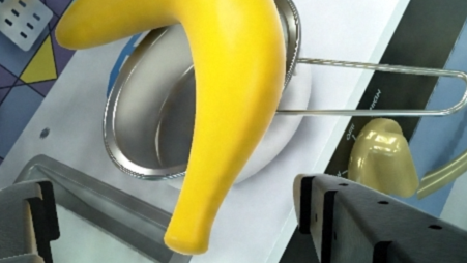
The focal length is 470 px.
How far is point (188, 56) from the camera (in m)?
0.246
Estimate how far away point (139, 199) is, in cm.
22.4
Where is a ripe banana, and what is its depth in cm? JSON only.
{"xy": [239, 12], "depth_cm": 15.2}
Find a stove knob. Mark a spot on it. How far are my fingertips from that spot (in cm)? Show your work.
Where the fingertips would meet: at (222, 189), depth ≈ 9.5 cm
Stove knob: at (382, 162), depth ≈ 19.6 cm
Ahead = object depth − fingertip depth = 19.6 − 9.5 = 10.1 cm
Right of the fingertips ≈ 6.7 cm
Down from the fingertips ≈ -0.7 cm
Distance = √(ahead² + right² + down²) = √(10.1² + 6.7² + (-0.7)²) = 12.1 cm
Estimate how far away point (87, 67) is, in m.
0.321
